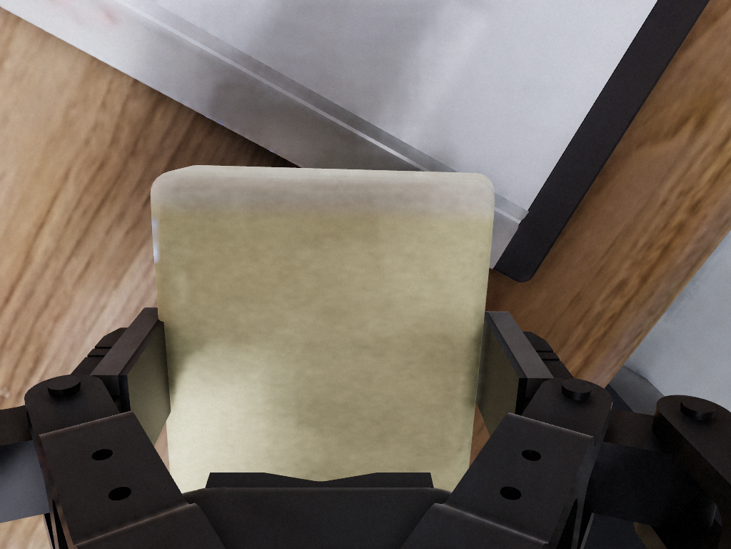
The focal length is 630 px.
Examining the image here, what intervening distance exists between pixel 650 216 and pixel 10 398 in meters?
0.221

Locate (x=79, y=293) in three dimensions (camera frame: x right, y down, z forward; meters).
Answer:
(-0.093, 0.006, 0.203)

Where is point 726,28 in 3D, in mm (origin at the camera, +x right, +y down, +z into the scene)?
(107, -73, 186)

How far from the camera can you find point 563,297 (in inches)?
8.23

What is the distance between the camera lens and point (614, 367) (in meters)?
0.217

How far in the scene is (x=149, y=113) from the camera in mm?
188

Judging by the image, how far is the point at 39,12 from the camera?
0.551 ft

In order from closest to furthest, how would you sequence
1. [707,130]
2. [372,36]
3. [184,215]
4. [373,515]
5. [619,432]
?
[373,515] → [619,432] → [184,215] → [372,36] → [707,130]

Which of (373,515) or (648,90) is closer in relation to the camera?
(373,515)

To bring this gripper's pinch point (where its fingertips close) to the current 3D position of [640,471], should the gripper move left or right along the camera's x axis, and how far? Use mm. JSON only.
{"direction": "right", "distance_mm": 54}

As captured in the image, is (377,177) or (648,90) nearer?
(377,177)

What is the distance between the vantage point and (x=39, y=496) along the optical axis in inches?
4.03

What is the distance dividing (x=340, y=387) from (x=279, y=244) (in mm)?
36

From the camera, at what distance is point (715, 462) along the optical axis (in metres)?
0.090

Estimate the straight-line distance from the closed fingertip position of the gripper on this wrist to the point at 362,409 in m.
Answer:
0.018

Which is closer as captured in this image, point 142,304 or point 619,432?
point 619,432

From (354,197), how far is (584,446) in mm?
68

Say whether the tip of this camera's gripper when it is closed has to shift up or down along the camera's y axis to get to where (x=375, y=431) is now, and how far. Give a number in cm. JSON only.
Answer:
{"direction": "down", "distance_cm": 1.9}

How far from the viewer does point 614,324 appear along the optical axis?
0.697 feet

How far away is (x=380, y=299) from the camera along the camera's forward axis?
0.446 ft

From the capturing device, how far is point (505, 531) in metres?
0.065

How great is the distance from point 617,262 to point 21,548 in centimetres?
23.5

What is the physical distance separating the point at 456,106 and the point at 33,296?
0.146 m

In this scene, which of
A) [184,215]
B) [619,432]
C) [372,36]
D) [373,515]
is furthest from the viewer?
[372,36]

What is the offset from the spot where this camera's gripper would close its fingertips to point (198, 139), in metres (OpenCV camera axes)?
(-0.042, -0.058, 0.038)

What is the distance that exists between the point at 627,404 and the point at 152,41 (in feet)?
1.723

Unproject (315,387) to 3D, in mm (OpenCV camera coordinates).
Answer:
(-11, 26, 142)
